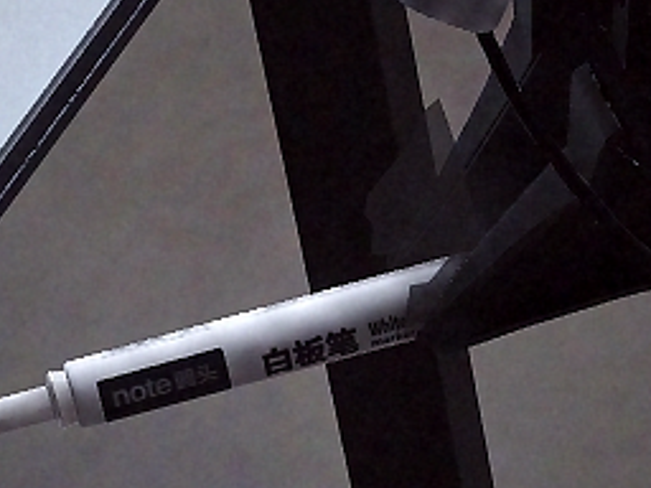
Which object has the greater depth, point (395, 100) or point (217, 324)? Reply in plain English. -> Point (395, 100), by depth.
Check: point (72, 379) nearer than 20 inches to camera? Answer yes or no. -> No
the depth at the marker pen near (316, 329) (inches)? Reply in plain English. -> 47.1 inches or so.
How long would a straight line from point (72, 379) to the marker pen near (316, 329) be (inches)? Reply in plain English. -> Close to 2.1 inches.
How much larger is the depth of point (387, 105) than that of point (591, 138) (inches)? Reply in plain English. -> I'd say 18.1 inches.
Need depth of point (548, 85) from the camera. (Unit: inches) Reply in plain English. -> About 47.0 inches.
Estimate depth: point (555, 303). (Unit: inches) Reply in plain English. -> 47.0 inches from the camera.
